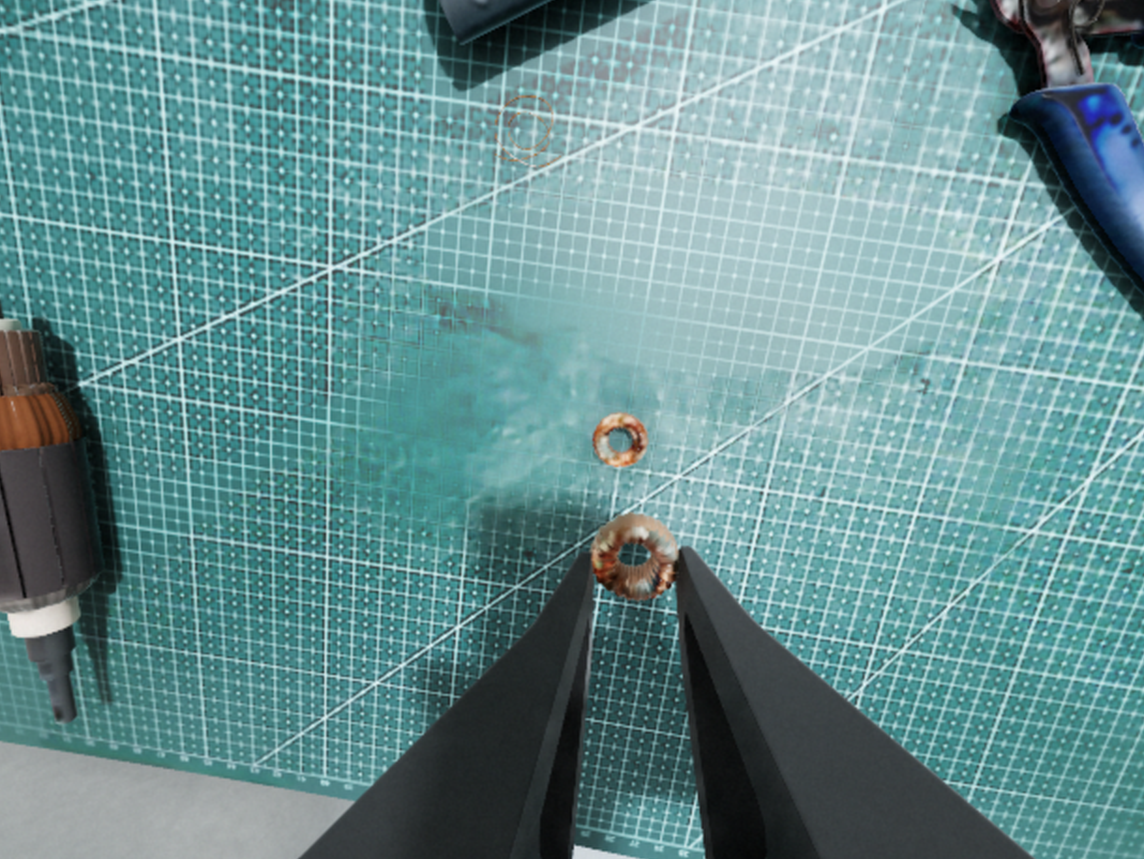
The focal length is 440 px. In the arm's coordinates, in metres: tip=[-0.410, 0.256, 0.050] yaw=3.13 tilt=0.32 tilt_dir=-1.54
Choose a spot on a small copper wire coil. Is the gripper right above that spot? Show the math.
Small copper wire coil: at (608, 452)
Going straight down, the gripper lands at: (632, 509)
Error right in the picture ~ -0.007 m
Error up in the picture ~ 0.022 m
Picture right, in the arm's axes = (cos(yaw), sin(yaw)) = (cos(3.13), sin(3.13)) = (-1.000, 0.012)
Picture up, in the arm's axes = (-sin(yaw), cos(yaw)) = (-0.012, -1.000)
Move = error right * picture right + error up * picture up = -0.007 * (-1.000, 0.012) + 0.022 * (-0.012, -1.000) = (0.007, -0.022) m
Goal = tip + move = (-0.410, 0.256) + (0.007, -0.022) = (-0.403, 0.234) m
Distance to move = sqrt(0.007**2 + (-0.022)**2) = 0.023 m
Lined up (within 0.02 m)? 0.023 >= 0.02, so no
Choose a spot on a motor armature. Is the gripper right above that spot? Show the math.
Motor armature: at (8, 466)
Going straight down, the gripper lands at: (632, 509)
Error right in the picture ~ -0.184 m
Error up in the picture ~ 0.020 m
Picture right, in the arm's axes = (cos(yaw), sin(yaw)) = (cos(3.13), sin(3.13)) = (-1.000, 0.012)
Picture up, in the arm's axes = (-sin(yaw), cos(yaw)) = (-0.012, -1.000)
Move = error right * picture right + error up * picture up = -0.184 * (-1.000, 0.012) + 0.020 * (-0.012, -1.000) = (0.184, -0.022) m
Goal = tip + move = (-0.410, 0.256) + (0.184, -0.022) = (-0.226, 0.234) m
Distance to move = sqrt(0.184**2 + (-0.022)**2) = 0.185 m
Lined up (within 0.02 m)? 0.185 >= 0.02, so no
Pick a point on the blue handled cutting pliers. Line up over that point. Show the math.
Blue handled cutting pliers: at (1103, 171)
Going straight down, the gripper lands at: (632, 509)
Error right in the picture ~ 0.120 m
Error up in the picture ~ 0.097 m
Picture right, in the arm's axes = (cos(yaw), sin(yaw)) = (cos(3.13), sin(3.13)) = (-1.000, 0.012)
Picture up, in the arm's axes = (-sin(yaw), cos(yaw)) = (-0.012, -1.000)
Move = error right * picture right + error up * picture up = 0.120 * (-1.000, 0.012) + 0.097 * (-0.012, -1.000) = (-0.121, -0.096) m
Goal = tip + move = (-0.410, 0.256) + (-0.121, -0.096) = (-0.531, 0.160) m
Distance to move = sqrt((-0.121)**2 + (-0.096)**2) = 0.154 m
Lined up before moving (within 0.02 m)? 0.154 >= 0.02, so no
